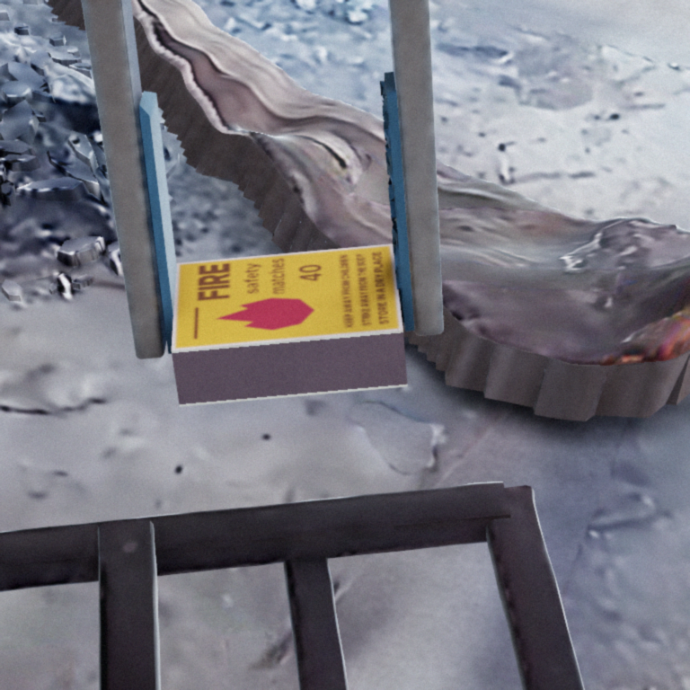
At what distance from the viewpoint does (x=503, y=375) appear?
70.5cm

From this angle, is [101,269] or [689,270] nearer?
[689,270]

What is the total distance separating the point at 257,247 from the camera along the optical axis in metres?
0.802

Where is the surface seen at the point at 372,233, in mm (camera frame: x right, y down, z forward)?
(10, -41, 770)

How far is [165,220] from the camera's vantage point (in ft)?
1.446

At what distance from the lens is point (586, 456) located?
698 mm

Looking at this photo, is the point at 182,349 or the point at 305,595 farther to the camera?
the point at 305,595

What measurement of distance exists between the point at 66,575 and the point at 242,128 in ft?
1.227

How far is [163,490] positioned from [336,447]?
0.198ft

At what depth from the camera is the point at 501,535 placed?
0.463 meters

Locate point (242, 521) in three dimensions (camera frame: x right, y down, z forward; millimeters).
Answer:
(-23, 40, 468)

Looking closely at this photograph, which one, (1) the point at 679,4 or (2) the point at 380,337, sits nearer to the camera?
(2) the point at 380,337

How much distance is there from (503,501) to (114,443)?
0.272m

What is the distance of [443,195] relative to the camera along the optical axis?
2.581 ft

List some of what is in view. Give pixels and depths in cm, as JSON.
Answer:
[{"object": "yellow matchbox", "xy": [340, 336], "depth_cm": 42.8}, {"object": "black iron grate", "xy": [53, 552], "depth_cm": 46.3}]

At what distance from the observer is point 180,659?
63.5 cm

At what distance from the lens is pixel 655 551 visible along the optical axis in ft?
2.171
